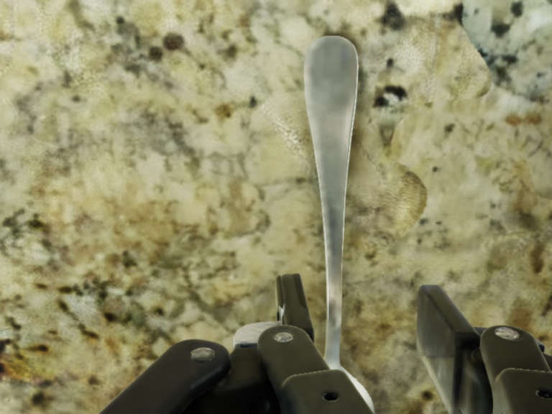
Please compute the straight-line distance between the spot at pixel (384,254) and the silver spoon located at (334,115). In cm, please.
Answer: 6.2 centimetres or so.
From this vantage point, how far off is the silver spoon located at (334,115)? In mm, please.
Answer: That's 212 millimetres.
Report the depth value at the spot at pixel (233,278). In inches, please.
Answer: 9.2 inches or so.
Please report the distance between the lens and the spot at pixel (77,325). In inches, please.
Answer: I'd estimate 9.3 inches.
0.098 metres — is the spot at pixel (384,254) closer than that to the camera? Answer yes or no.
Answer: no
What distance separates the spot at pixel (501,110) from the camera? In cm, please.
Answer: Depth: 21.9 centimetres.
